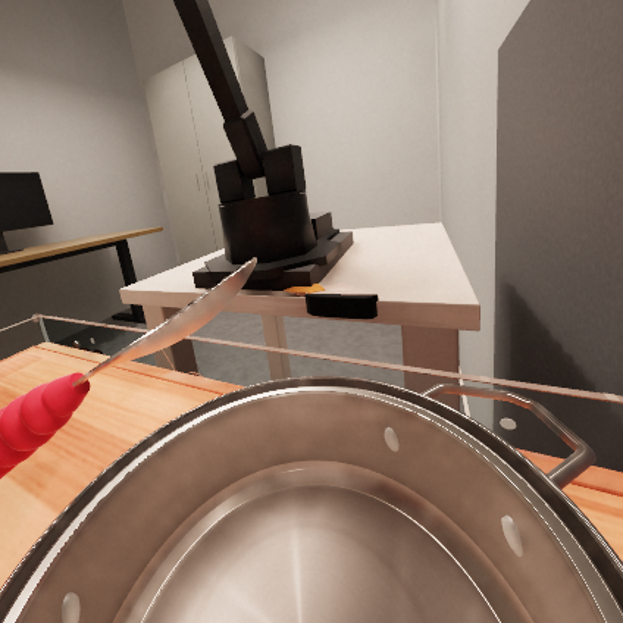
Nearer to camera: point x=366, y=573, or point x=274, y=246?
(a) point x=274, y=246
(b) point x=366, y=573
b
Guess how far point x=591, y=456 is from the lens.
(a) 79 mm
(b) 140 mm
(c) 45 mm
a
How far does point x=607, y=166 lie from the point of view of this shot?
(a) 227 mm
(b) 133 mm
a
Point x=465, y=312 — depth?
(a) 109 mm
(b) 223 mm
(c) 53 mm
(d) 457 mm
b
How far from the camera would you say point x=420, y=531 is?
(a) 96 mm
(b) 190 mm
a
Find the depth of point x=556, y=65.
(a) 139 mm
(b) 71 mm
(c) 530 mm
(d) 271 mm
d
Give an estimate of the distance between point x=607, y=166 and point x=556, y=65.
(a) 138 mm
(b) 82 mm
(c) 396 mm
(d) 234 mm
a
